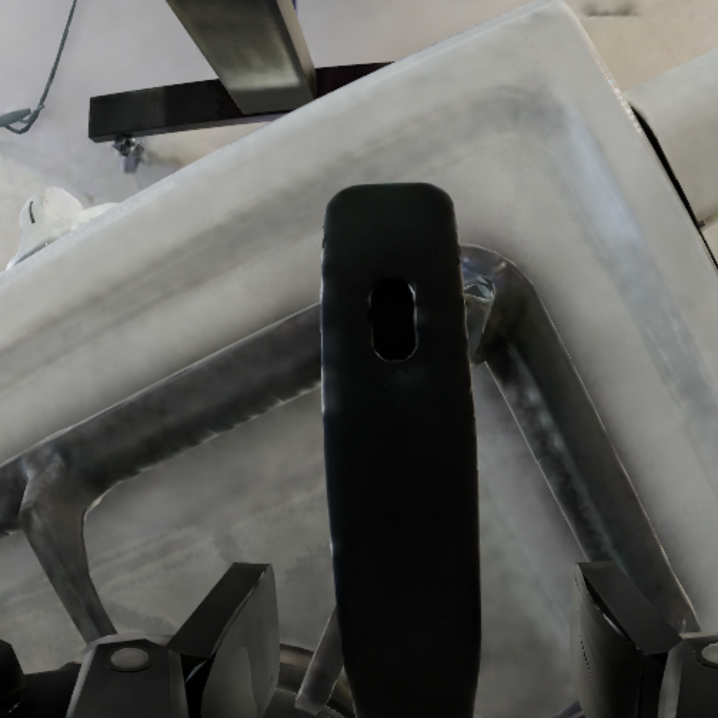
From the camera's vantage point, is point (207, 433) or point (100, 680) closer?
point (100, 680)

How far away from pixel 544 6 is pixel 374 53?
3.311 ft

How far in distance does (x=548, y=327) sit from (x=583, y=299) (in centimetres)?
1.7

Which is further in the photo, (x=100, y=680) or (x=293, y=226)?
(x=293, y=226)

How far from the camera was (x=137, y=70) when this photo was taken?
112.6 centimetres

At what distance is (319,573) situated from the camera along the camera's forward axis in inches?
8.22

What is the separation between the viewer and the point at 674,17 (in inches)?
41.04

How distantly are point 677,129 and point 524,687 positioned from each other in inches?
6.81

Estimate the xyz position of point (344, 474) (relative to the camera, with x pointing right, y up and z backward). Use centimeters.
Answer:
(-0.2, -1.6, -9.5)

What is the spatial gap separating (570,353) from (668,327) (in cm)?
2.7

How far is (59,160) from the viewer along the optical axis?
1.139m

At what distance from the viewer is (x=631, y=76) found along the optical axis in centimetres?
105.1

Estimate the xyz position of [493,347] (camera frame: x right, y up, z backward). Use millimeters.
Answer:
(32, 3, -169)

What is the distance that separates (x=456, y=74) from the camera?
0.549 feet

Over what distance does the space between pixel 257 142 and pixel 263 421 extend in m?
0.075

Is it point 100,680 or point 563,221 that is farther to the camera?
point 563,221

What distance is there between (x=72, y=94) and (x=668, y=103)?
1.211m

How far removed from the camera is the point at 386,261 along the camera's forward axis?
0.307ft

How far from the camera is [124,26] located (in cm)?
112.9

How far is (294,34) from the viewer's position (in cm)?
77.8

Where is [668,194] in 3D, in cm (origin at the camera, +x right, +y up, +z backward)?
(7.9, 4.1, -16.4)
